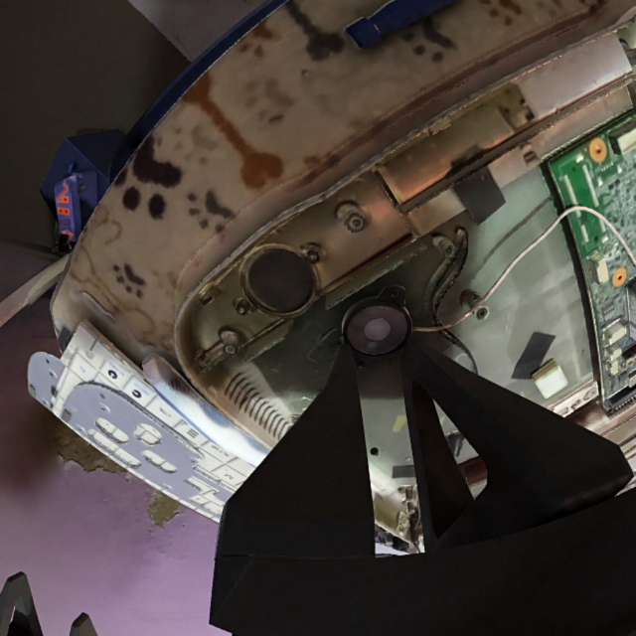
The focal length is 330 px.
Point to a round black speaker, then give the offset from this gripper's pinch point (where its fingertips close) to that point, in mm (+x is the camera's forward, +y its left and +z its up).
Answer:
[362,326], offset (-7, 6, 10)

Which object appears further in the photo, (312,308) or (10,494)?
(10,494)

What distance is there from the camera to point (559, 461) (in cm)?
3.6

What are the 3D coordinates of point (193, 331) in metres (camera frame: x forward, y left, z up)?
(0.112, 0.045, -0.005)

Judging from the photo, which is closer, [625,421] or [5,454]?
[625,421]

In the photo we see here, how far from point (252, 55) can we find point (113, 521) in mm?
567

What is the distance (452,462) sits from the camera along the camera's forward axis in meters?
0.08

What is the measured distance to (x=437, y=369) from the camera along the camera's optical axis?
0.08 meters

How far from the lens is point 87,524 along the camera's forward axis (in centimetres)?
34.5

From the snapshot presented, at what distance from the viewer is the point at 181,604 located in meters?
0.30

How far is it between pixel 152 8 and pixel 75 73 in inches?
20.01

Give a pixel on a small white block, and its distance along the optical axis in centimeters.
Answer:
(552, 378), 11.1 centimeters

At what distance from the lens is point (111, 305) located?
121 mm

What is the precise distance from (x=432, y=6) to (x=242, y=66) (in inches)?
2.13

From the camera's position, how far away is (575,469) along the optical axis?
3.3 centimetres

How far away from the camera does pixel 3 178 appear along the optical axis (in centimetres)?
76.3

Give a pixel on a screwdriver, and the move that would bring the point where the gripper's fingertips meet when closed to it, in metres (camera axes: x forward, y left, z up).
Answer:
[395, 14], offset (-0.055, 0.000, 0.087)

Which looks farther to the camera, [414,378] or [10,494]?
[10,494]

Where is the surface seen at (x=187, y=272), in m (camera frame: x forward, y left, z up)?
(0.109, 0.046, 0.016)

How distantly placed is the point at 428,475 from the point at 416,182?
79 millimetres

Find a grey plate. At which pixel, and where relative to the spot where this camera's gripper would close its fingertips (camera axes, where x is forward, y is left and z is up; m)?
(109, 403), offset (0.028, 0.124, -0.031)
